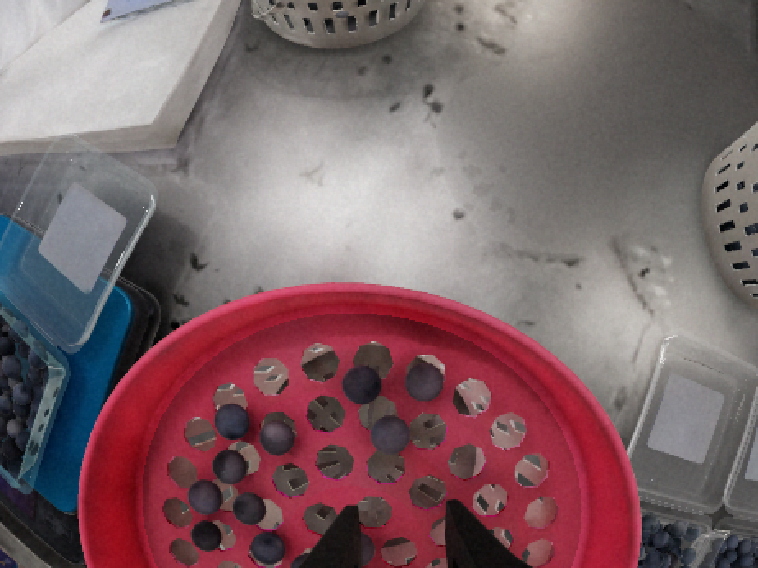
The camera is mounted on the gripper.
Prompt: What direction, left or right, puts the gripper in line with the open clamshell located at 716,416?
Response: right

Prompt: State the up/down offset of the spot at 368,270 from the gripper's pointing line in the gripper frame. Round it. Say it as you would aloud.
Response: two centimetres up

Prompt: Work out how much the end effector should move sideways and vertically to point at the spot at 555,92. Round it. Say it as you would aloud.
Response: thirteen centimetres to the right; fifteen centimetres up

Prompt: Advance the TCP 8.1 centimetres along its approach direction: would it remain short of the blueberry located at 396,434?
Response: no

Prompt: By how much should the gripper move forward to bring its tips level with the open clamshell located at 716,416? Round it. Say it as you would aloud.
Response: fifteen centimetres

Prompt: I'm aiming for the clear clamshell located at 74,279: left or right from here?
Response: left

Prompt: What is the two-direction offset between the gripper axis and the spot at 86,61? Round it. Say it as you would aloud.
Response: twenty-six centimetres to the left; twenty centimetres up

